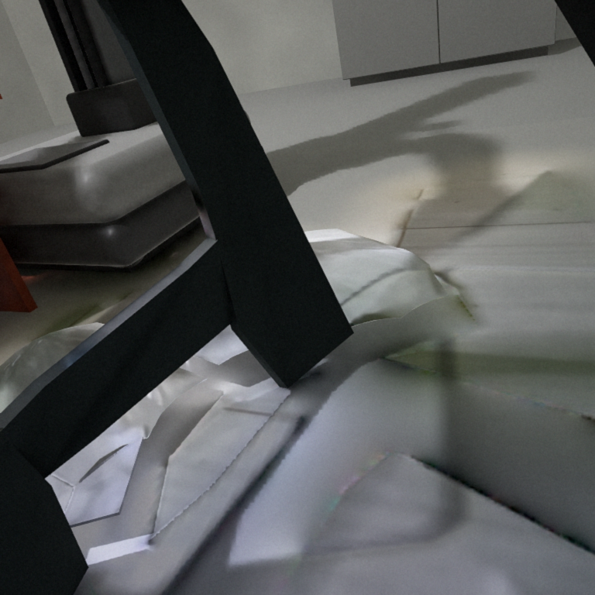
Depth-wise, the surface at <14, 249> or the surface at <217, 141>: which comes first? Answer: the surface at <217, 141>
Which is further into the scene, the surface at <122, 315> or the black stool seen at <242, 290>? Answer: the black stool seen at <242, 290>
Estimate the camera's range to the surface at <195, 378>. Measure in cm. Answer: 49.7 cm
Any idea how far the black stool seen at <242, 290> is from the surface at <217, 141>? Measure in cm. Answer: 13.4 cm
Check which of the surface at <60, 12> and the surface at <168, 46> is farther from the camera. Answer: the surface at <60, 12>
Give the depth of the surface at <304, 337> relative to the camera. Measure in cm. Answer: 48.8 cm
